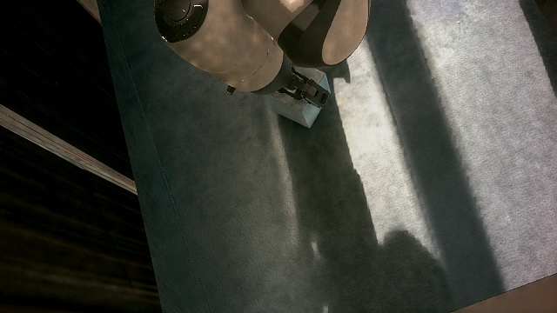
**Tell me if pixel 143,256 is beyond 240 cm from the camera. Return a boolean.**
False

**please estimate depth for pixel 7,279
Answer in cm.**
Roughly 59.9 cm.

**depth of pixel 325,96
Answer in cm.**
Roughly 77.8 cm.

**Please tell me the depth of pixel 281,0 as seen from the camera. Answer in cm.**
Roughly 54.1 cm.

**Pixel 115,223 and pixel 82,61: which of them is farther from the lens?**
Pixel 82,61.

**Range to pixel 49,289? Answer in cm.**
Roughly 66.4 cm.

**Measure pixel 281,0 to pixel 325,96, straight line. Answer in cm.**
Roughly 25.4 cm.

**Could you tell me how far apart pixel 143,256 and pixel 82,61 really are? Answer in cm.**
Roughly 47.7 cm.

